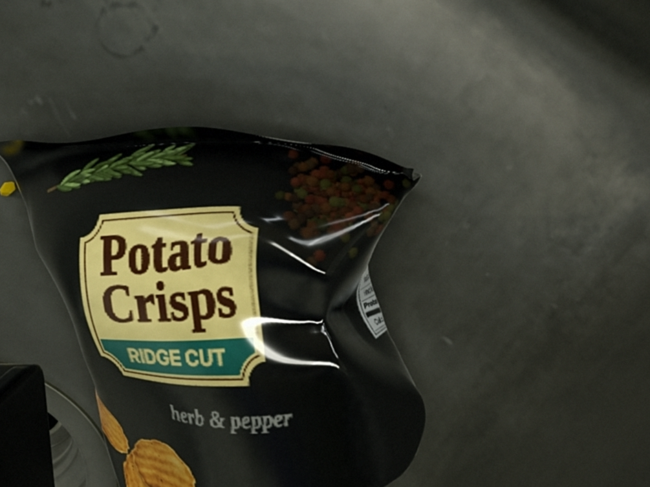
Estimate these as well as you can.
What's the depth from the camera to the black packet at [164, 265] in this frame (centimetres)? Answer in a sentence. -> The black packet at [164, 265] sits about 18.1 cm away.
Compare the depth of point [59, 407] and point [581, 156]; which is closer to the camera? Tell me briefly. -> Looks like point [581, 156].
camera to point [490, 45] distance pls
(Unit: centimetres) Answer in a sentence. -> Its depth is about 20.1 cm.
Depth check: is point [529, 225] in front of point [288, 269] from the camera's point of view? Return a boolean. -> false
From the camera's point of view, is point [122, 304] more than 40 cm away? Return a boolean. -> false
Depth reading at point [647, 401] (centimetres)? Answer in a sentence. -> I'd estimate 20.2 cm.
